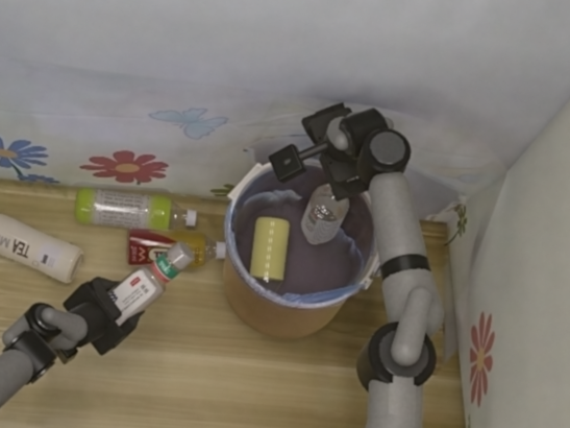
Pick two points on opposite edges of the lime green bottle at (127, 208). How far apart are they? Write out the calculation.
Actual size ≈ 19.8 cm
Edges: (75, 204), (187, 214)
Size in pixels = √((187 − 75)² + (214 − 204)²) = 112 px
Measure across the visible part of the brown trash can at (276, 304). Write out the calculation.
Actual size ≈ 19.2 cm
Edges: (223, 283), (324, 324)
Size in pixels = √((324 − 223)² + (324 − 283)²) = 109 px
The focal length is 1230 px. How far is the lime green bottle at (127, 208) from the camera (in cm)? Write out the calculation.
Depth = focal length × actual size ÷ size in pixels = 1230 × 19.8 ÷ 112 = 217.4 cm
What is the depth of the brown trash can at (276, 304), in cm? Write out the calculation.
Depth = focal length × actual size ÷ size in pixels = 1230 × 19.2 ÷ 109 = 216.7 cm
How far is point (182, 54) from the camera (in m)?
1.674
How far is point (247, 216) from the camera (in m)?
2.102
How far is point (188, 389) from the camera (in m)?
2.172
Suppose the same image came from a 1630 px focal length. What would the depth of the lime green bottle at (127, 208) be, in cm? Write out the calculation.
Depth = focal length × actual size ÷ size in pixels = 1630 × 19.8 ÷ 112 = 288.2 cm
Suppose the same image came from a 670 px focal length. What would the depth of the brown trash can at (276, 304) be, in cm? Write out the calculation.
Depth = focal length × actual size ÷ size in pixels = 670 × 19.2 ÷ 109 = 118.0 cm
